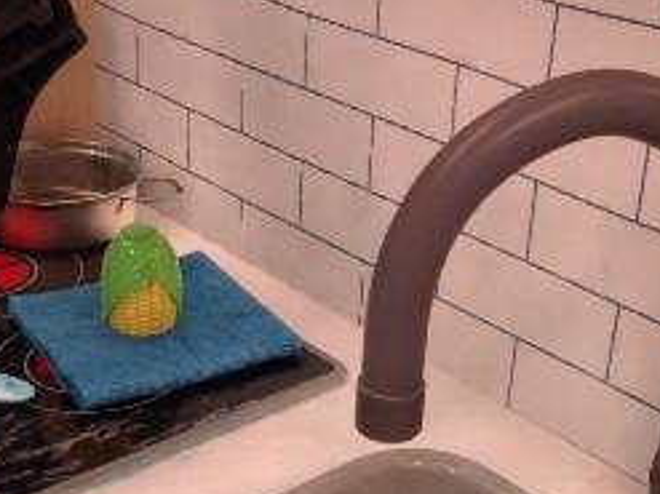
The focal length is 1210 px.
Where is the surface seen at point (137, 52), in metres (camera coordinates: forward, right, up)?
(0.710, -0.110, 0.111)

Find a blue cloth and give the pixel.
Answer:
[110, 361]

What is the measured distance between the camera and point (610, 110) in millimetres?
357

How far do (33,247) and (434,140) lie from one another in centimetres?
24.4

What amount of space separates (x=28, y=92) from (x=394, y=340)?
26.4 cm

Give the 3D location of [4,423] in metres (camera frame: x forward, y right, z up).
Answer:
(0.511, -0.137, -0.074)

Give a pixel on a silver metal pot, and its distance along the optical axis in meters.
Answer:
(78,190), 0.743 meters

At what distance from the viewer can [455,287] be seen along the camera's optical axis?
1.821 ft

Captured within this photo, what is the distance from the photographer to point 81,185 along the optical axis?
74.2cm

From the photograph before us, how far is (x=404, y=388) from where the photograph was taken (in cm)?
38.0

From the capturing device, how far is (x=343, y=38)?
1.880 feet

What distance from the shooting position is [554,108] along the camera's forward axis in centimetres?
35.4

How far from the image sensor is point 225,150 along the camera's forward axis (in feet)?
2.191

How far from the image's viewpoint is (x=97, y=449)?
0.496m
